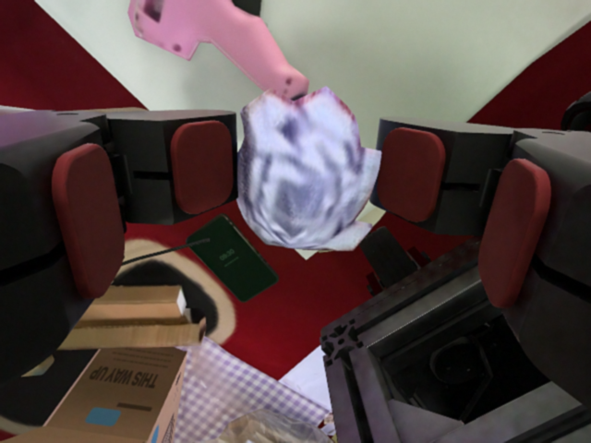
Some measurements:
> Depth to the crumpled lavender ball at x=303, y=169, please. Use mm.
132 mm
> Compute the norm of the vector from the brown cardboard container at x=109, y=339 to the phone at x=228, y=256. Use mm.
231 mm
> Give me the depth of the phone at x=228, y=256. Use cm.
52.0 cm
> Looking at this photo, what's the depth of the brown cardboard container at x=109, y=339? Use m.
0.522 m
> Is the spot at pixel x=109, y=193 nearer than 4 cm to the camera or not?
no
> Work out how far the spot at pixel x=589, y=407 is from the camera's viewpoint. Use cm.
6.0 cm
